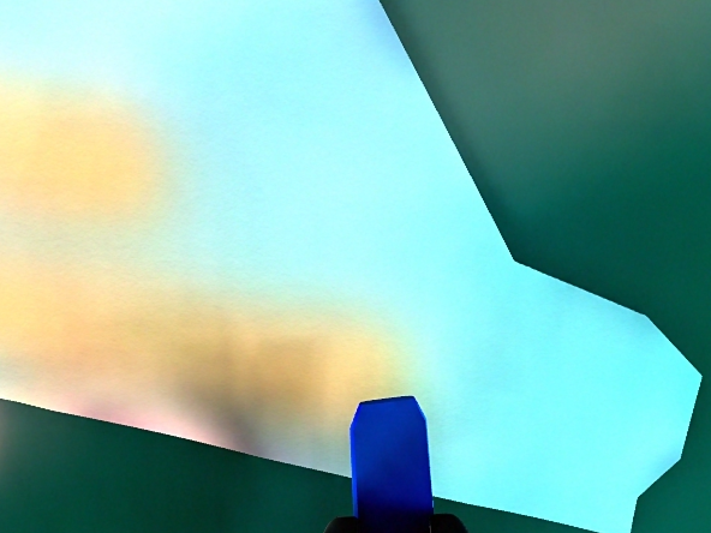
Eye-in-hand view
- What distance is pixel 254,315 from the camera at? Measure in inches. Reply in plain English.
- The range from the camera to pixel 254,315 is 4.7 in.
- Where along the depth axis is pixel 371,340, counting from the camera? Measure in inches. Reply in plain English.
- The depth at pixel 371,340 is 4.8 in.
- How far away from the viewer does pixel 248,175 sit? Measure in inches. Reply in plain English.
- Pixel 248,175 is at a depth of 4.5 in.
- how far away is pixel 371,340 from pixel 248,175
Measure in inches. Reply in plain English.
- distance from pixel 248,175 to pixel 371,340 is roughly 1.0 in
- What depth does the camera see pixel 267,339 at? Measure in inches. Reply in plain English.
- In this image, the depth of pixel 267,339 is roughly 4.7 in.
